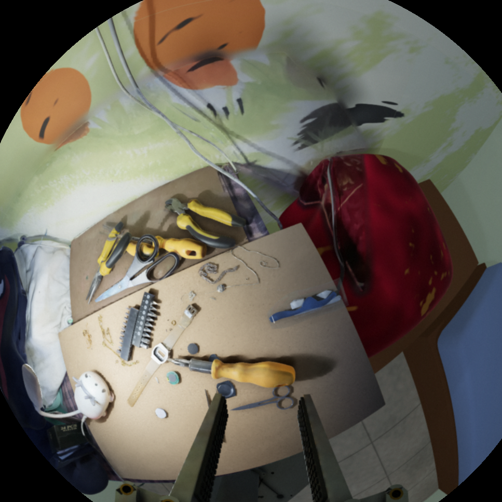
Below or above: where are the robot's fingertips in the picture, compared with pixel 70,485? Above
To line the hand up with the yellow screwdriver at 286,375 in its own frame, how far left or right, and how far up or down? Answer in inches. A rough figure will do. 1 in right, then 2 in down
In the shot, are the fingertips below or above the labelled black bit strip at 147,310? Below
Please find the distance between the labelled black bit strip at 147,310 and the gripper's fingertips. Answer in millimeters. 234 mm
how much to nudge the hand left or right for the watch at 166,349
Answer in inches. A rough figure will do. 6 in left
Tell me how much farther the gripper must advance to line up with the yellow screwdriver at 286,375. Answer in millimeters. 106 mm
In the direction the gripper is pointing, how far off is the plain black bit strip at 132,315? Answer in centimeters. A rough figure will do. 15 cm
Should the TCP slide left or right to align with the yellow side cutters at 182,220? Left
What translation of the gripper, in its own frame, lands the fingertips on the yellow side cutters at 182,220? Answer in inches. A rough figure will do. 5 in left, then 6 in up, then 8 in forward
